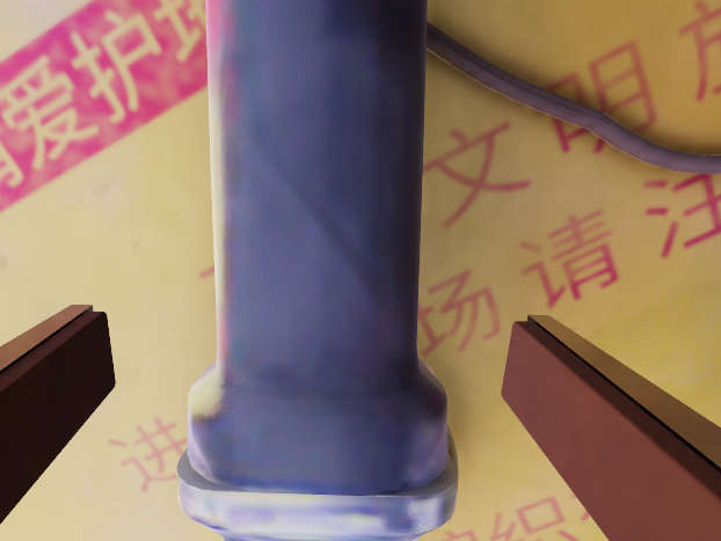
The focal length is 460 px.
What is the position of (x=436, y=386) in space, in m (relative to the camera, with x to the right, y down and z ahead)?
(0.019, 0.032, 0.125)

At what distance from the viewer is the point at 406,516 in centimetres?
10.4

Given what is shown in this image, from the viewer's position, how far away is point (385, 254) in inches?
4.26

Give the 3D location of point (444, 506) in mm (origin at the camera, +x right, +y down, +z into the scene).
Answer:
(19, 56, 109)

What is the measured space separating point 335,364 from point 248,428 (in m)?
0.025

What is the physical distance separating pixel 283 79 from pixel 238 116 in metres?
0.013

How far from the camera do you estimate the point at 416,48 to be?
110 millimetres

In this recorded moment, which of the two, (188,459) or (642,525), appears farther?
(188,459)

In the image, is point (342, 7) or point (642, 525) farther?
point (342, 7)

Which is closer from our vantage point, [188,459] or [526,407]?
[526,407]

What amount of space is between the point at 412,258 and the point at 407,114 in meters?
0.033

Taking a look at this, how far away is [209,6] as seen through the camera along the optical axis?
108 mm

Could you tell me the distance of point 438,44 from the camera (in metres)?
0.162

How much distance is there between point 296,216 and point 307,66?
0.032 metres

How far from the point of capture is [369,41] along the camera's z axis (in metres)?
0.102

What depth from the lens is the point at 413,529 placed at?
105 mm

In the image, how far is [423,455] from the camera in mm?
109
